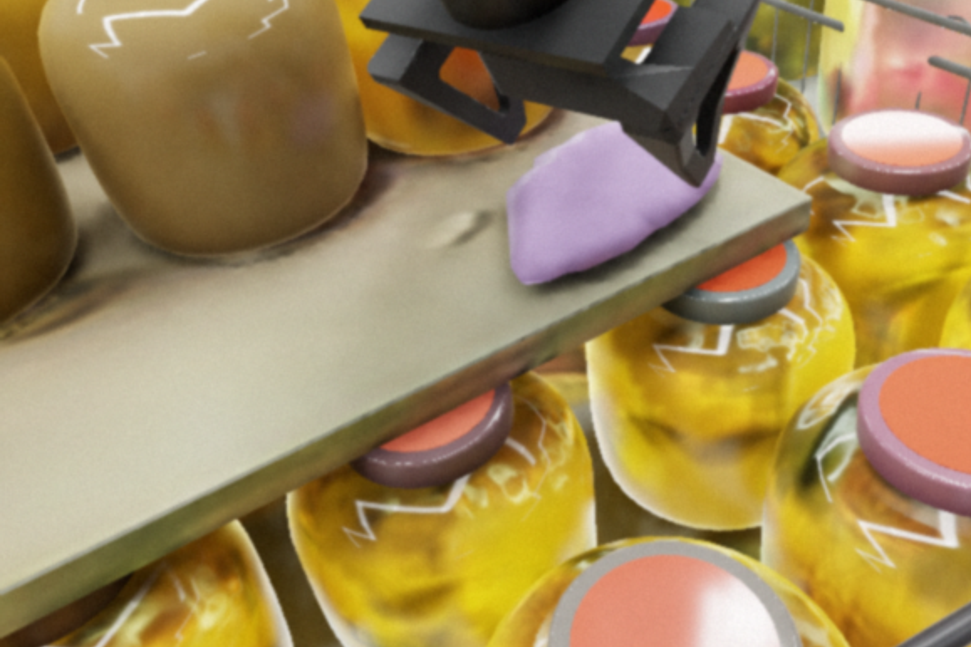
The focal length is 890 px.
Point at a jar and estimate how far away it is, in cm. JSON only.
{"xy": [207, 131], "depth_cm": 35.0}
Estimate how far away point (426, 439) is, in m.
0.323
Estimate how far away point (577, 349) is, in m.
0.558
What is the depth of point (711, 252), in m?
0.374
